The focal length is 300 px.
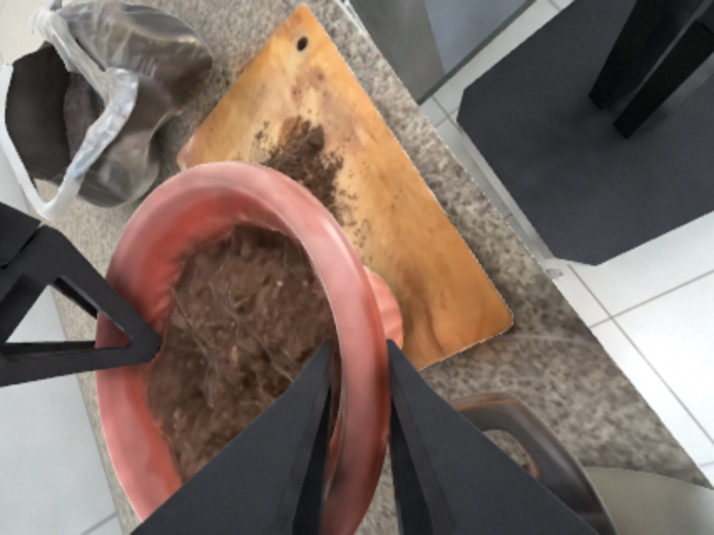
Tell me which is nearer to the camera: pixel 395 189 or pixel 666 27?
pixel 395 189

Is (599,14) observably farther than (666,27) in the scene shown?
Yes

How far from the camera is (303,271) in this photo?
119 mm

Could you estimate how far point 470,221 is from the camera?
0.727 ft

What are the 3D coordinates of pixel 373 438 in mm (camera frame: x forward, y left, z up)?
(87, -5, -49)

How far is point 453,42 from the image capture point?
3.080 ft

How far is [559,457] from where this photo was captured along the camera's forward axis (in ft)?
0.416

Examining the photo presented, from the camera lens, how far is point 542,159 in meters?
0.814

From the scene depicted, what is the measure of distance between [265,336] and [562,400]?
0.193 m

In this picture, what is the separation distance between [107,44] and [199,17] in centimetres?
11.2

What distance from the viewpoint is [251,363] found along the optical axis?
0.148m

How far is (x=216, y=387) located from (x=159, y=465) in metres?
0.045

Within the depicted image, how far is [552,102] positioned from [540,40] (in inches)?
6.77

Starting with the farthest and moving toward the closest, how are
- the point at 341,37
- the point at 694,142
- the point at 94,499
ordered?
1. the point at 694,142
2. the point at 94,499
3. the point at 341,37

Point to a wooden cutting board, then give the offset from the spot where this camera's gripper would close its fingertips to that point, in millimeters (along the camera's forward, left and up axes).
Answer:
(430,298), offset (113, -53, 8)

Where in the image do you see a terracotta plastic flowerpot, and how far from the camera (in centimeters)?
[146,238], 15.2 centimeters

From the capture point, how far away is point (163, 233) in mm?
152

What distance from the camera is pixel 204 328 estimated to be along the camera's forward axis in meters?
0.154

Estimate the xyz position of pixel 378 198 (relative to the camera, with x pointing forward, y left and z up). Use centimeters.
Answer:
(23.9, -1.6, 5.5)
